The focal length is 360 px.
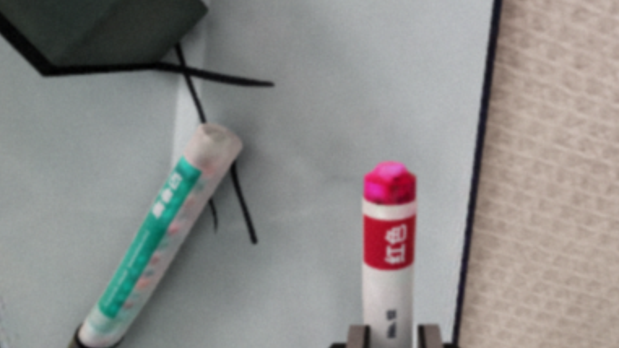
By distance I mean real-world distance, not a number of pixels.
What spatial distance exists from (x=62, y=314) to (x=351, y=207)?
147 mm

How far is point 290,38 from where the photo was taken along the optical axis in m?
0.138

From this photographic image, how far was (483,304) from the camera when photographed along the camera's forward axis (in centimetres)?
16.6

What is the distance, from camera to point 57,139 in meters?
0.172

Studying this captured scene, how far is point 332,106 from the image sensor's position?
0.143 metres

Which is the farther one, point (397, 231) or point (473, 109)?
point (473, 109)

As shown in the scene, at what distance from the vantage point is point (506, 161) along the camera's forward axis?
0.462 ft

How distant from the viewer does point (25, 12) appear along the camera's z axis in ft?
0.347

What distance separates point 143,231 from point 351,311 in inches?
3.68

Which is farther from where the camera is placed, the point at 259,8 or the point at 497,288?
the point at 497,288

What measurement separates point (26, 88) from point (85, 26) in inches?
3.16

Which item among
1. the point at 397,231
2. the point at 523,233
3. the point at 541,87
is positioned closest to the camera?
the point at 397,231

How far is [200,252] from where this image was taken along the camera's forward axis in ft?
0.585

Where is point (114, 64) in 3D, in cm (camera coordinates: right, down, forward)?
(-5.8, -3.5, 13.0)

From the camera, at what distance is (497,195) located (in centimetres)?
14.7

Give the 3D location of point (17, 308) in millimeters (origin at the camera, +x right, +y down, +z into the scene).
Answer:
(-128, 61, 207)

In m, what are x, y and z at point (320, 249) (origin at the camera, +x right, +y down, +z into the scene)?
(0.008, 0.033, 0.166)

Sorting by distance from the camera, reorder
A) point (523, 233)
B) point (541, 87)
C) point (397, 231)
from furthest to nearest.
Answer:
point (523, 233) → point (541, 87) → point (397, 231)

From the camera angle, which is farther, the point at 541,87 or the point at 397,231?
the point at 541,87

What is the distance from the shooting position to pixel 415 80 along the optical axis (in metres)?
0.133

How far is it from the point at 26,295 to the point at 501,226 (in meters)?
0.219

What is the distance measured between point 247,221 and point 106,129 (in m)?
0.065
